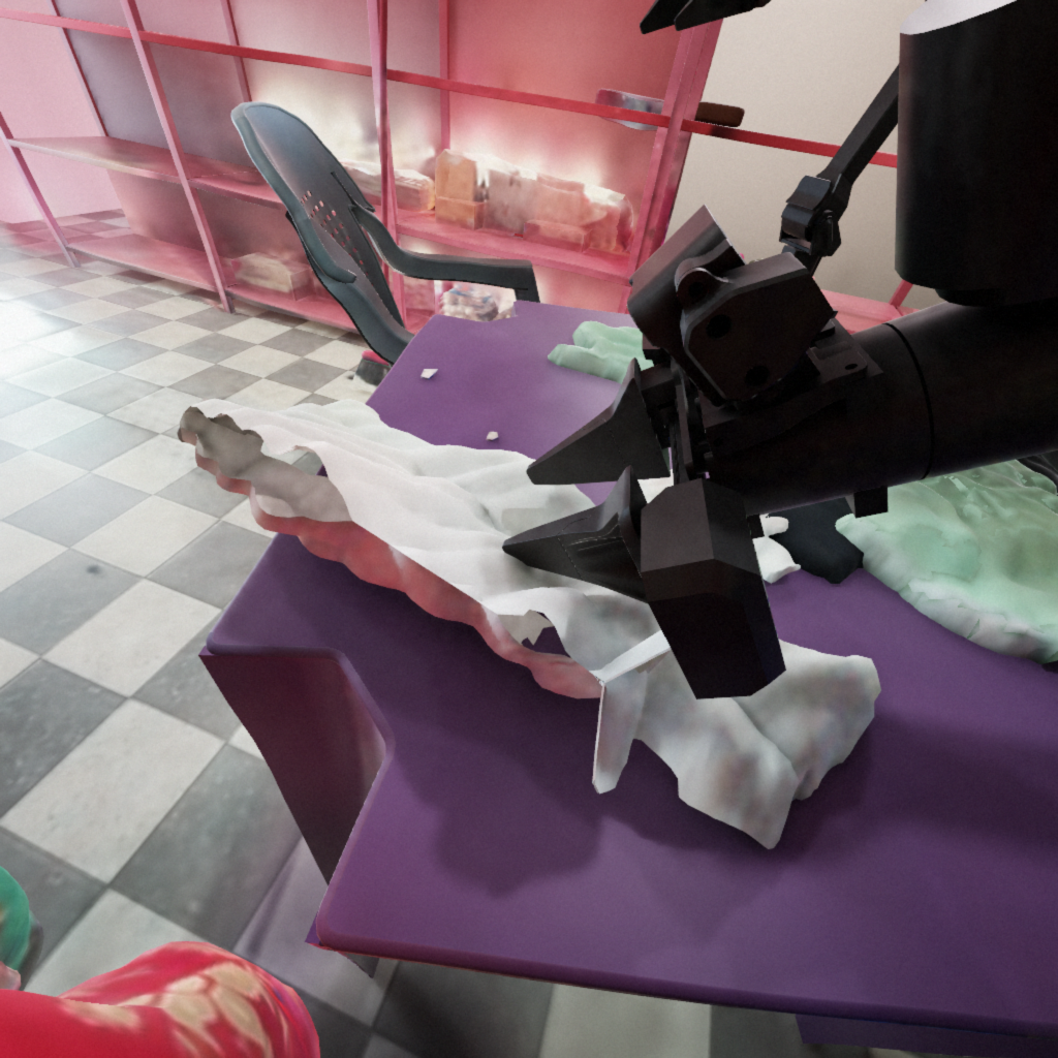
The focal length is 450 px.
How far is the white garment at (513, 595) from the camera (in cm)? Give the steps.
Real span ≈ 35.5 cm
Opposite edges: (192, 405), (822, 778)
Apparent span = √((822 − 192)² + (778 − 405)²) = 732 px
Distance from the camera = focal length × real span / apparent span = 450 × 35.5 / 732 = 21.8 cm
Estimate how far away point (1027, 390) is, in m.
0.13
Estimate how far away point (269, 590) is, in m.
0.26
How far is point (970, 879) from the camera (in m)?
0.19
